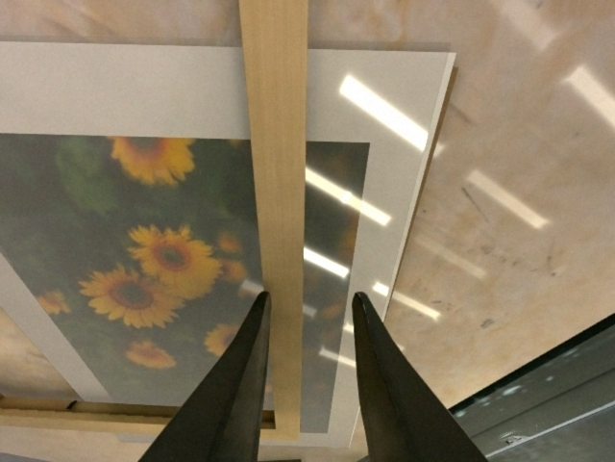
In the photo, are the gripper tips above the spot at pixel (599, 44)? No.
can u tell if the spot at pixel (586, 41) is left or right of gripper Right.
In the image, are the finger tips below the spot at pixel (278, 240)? Yes.
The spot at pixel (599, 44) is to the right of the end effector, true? Yes.
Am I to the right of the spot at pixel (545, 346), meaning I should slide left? No.
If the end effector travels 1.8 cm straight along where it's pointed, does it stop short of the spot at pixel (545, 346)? Yes.
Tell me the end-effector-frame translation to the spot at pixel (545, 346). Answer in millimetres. 215 mm to the right; 86 mm down; 34 mm forward.
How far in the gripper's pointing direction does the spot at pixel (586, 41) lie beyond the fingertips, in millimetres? 41 mm.
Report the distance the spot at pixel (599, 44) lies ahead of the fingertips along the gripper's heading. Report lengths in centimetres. 4.1 cm.
